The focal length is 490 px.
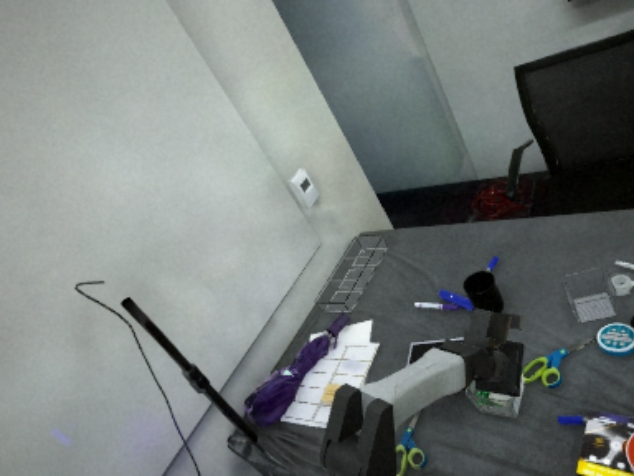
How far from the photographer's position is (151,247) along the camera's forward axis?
1.284 metres

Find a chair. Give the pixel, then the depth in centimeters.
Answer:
(565, 106), 191.1 centimeters

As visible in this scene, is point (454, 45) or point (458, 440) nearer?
point (458, 440)

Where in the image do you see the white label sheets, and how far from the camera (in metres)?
[331, 367], 1.446 metres

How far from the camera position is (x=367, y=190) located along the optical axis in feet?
6.575

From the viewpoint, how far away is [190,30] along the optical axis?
1.413 meters

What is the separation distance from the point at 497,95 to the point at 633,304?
171.6 cm

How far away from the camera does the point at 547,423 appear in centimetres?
101.0

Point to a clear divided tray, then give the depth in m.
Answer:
(339,293), 1.708 m

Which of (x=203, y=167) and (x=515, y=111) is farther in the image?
(x=515, y=111)

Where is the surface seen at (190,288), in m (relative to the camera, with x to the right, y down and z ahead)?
(-0.346, 0.138, 1.364)

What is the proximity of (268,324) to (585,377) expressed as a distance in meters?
0.900

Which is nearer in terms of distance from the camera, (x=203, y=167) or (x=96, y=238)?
(x=96, y=238)

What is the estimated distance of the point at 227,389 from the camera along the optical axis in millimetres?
1439

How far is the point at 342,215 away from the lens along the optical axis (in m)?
1.877

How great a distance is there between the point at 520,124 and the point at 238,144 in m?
1.755

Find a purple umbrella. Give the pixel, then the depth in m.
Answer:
(263, 410), 1.365 m

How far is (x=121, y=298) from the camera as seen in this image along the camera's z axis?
1.219 m

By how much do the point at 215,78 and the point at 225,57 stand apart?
0.087 m

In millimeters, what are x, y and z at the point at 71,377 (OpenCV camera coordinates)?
(-550, 313, 1125)

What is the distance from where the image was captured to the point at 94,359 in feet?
3.821
